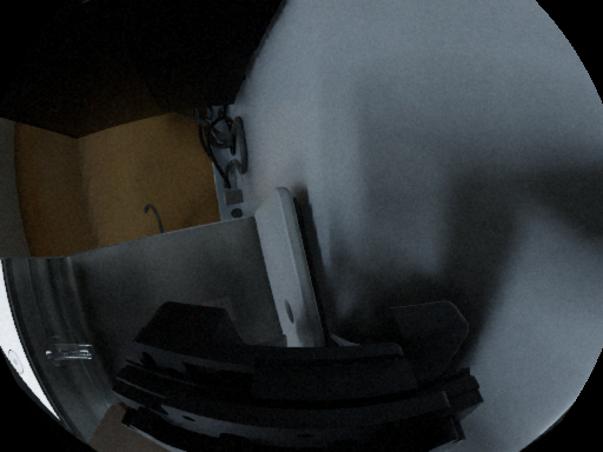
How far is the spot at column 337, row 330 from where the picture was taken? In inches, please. 5.7 inches
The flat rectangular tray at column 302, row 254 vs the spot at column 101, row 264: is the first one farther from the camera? Nope
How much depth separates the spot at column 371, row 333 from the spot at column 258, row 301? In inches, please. 4.2 inches
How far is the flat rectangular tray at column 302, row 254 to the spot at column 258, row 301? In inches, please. 4.3 inches
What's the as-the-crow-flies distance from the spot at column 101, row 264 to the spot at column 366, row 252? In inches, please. 9.4 inches
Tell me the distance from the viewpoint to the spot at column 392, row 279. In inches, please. 3.3 inches
